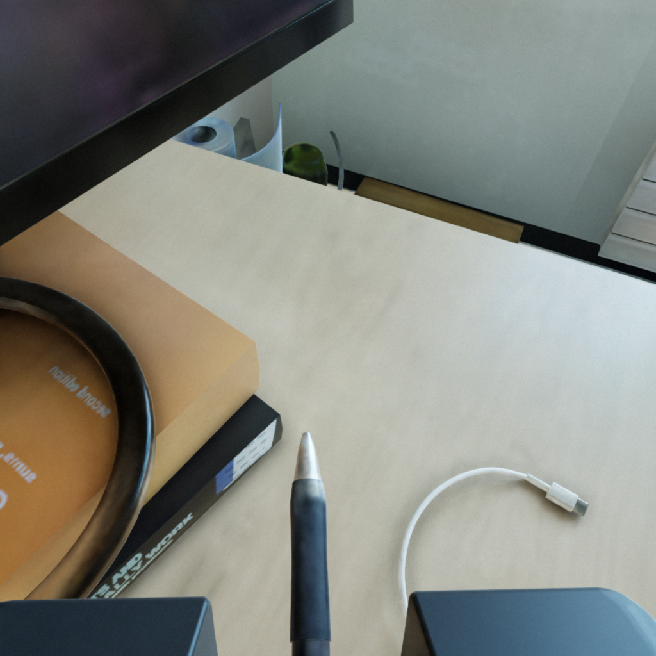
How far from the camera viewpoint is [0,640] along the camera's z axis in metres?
0.043

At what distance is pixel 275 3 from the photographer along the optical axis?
25.6 cm

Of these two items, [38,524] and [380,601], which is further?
[380,601]

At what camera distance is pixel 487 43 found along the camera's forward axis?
1.191 meters

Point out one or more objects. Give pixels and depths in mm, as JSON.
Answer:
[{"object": "pen", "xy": [316, 580], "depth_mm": 151}, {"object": "white charging cable", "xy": [560, 492], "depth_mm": 314}]

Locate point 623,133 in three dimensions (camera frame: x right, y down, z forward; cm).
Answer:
(63.5, -41.8, 121.6)

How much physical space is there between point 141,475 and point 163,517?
0.057 metres

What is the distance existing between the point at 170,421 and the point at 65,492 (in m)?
0.050

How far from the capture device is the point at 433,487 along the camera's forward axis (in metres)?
0.318

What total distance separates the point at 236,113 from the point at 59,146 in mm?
1238

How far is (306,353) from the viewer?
1.215 feet

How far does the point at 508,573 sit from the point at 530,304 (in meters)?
0.189

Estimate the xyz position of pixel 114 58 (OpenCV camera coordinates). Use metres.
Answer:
(-0.077, -0.097, 0.204)

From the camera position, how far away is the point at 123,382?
0.821 ft

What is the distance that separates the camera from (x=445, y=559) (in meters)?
0.295

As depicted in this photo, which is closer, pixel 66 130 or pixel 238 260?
pixel 66 130

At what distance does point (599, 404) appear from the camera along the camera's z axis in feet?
1.170

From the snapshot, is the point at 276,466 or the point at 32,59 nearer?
the point at 32,59
